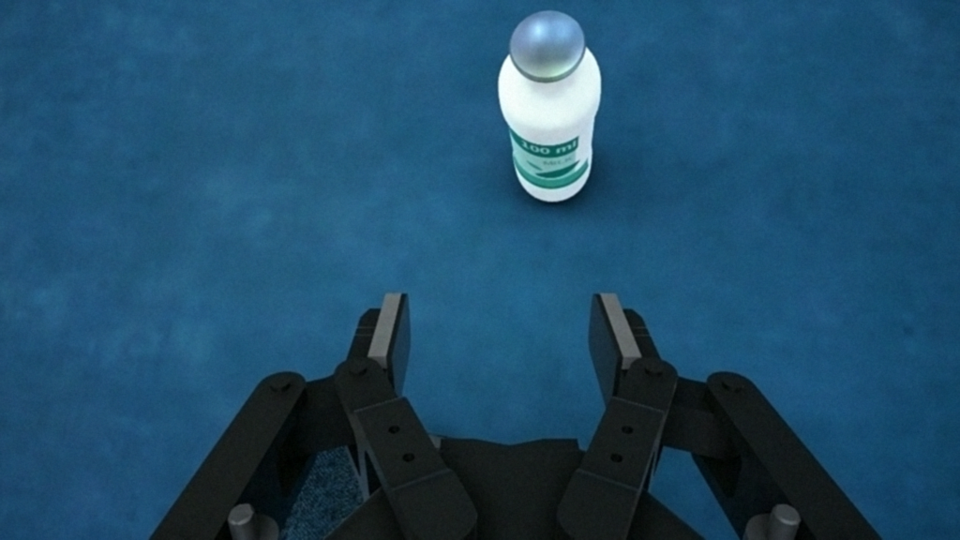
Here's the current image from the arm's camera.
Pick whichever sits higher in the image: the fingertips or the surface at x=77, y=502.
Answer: the fingertips
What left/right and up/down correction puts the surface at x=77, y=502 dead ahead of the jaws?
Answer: left: 8 in; down: 6 in
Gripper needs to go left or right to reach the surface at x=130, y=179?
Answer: left
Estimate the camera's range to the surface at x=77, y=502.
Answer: 12 in
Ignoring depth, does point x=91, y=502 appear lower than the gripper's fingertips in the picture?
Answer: yes
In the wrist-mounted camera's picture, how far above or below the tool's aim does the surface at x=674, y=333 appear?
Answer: down: 2 in
